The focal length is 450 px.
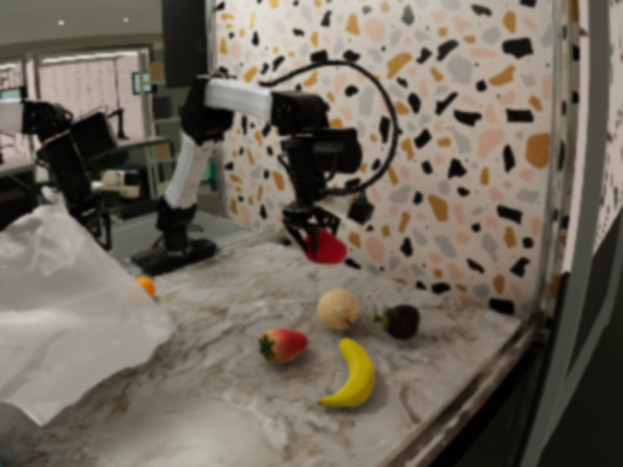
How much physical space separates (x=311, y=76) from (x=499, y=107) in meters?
0.497

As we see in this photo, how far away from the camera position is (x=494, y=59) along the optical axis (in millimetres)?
740

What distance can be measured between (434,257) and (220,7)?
0.974m

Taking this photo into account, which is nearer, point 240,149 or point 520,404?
point 520,404

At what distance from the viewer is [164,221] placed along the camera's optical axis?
1.017 m

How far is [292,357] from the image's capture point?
0.669 metres

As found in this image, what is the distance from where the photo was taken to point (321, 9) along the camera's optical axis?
3.298 ft

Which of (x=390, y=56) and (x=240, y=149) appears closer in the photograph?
(x=390, y=56)

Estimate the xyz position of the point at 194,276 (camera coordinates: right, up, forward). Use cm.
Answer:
(-26.8, -9.8, 100.9)

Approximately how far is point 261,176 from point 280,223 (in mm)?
148

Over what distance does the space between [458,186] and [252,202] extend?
0.682 m

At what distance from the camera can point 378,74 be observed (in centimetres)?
94.3

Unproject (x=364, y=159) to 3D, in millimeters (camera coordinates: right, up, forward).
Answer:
(122, 170, 1024)

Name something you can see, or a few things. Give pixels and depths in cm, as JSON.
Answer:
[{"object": "yellow banana", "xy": [356, 392], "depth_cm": 56.5}, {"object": "white plastic bag", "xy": [76, 326], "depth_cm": 57.2}, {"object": "red fruit", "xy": [325, 245], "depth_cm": 78.7}, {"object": "cream colored pear", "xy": [330, 307], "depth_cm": 75.0}]

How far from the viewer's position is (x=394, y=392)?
596 mm

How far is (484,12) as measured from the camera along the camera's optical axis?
0.727 meters

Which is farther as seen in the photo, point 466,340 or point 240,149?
point 240,149

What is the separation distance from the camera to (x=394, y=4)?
2.839ft
